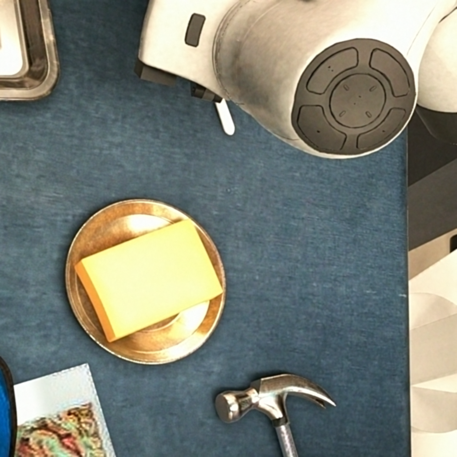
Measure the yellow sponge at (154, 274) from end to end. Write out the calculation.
Real size ~ 10.4 cm
Endpoints: (91, 302), (206, 253)
Apparent size = sqrt((206 - 91)**2 + (302 - 253)**2) = 125 px
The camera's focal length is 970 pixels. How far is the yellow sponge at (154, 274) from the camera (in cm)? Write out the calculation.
Distance from the camera = focal length * real size / apparent size = 970 * 10.4 / 125 = 80.7 cm
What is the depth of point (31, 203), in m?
0.796
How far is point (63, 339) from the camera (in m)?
0.773
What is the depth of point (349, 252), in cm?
90.3
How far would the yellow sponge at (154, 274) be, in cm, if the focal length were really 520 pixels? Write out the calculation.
Distance from the camera = focal length * real size / apparent size = 520 * 10.4 / 125 = 43.3 cm
